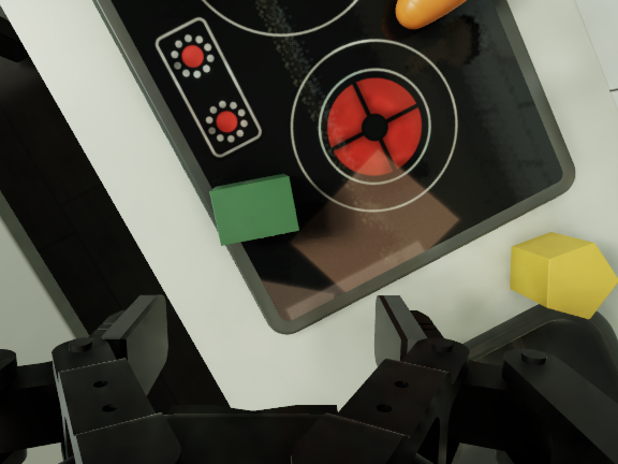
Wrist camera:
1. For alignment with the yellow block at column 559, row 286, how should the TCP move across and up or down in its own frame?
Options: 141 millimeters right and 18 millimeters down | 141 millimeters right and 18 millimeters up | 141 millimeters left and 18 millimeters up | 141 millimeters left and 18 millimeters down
141 millimeters right and 18 millimeters down
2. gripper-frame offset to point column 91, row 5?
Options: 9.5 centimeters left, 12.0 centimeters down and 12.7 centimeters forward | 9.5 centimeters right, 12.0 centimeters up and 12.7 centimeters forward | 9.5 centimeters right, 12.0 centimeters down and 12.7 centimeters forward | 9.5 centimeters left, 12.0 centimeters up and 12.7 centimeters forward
9.5 centimeters left, 12.0 centimeters up and 12.7 centimeters forward
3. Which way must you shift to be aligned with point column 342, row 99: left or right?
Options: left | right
right
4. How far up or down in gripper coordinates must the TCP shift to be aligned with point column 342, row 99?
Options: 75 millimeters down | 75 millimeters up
75 millimeters up
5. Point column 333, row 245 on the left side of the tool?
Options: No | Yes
No
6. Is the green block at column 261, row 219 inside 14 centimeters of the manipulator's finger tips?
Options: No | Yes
Yes
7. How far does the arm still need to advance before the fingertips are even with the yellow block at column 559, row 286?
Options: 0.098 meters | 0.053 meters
0.098 meters
